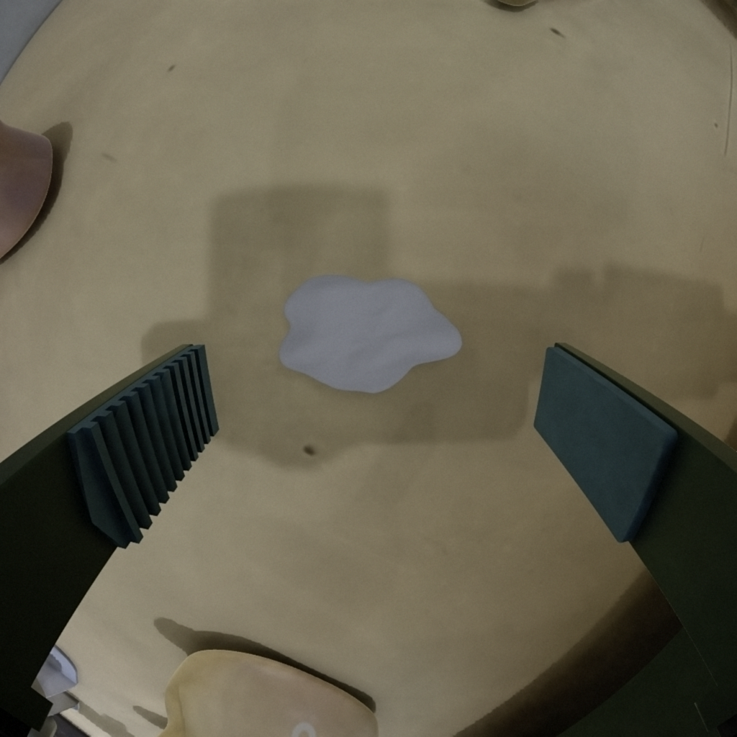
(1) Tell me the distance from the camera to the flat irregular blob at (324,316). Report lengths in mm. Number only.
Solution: 121
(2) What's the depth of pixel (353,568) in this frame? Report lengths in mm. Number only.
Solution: 156
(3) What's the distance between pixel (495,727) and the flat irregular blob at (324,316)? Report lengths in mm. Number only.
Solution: 356
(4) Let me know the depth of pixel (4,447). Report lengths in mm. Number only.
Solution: 152
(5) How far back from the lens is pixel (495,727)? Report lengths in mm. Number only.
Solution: 185
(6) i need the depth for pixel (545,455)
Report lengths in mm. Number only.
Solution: 148
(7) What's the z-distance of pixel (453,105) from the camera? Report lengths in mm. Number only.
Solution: 127
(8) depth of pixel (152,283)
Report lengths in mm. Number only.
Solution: 138
